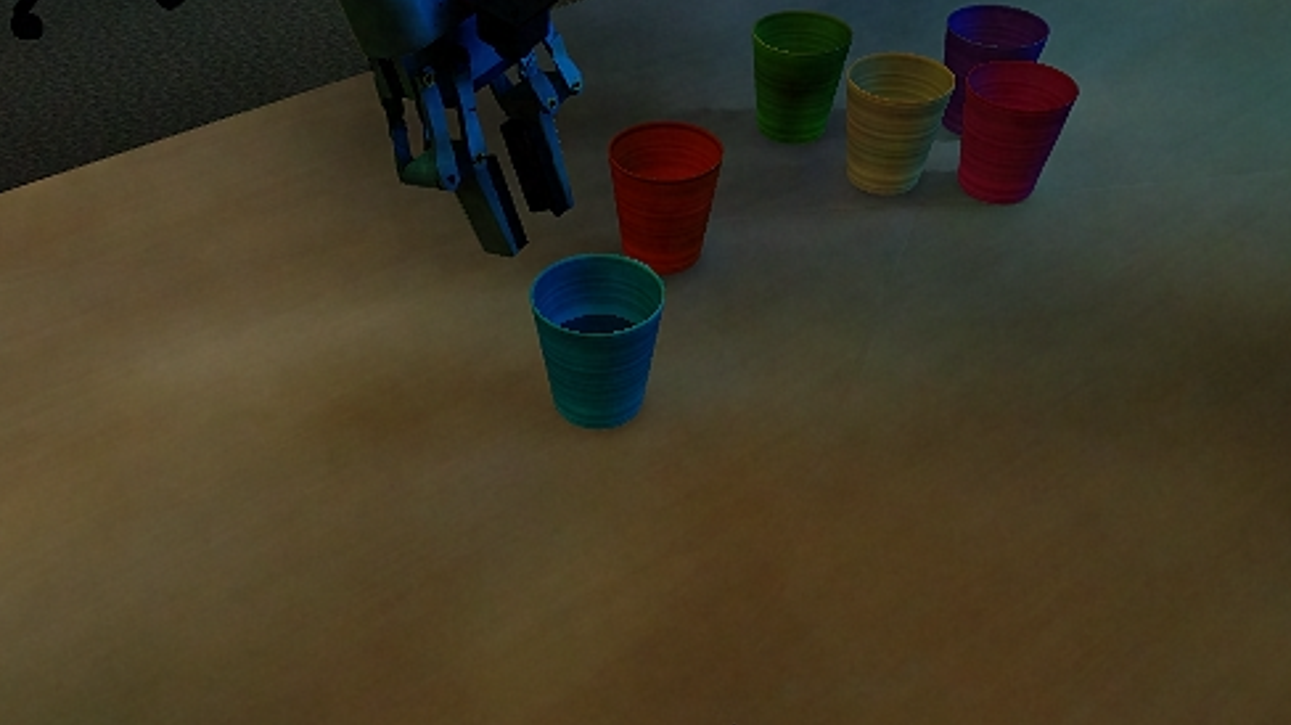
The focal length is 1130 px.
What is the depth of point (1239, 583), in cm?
59.2
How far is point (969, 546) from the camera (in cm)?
61.4
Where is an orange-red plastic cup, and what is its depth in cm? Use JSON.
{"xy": [667, 170], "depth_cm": 80.4}
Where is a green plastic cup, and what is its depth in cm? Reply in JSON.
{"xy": [797, 70], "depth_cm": 86.4}
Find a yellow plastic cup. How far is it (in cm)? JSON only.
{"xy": [879, 133], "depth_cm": 82.2}
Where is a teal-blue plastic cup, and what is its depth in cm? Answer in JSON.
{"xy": [575, 297], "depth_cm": 68.6}
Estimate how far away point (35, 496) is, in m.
0.656
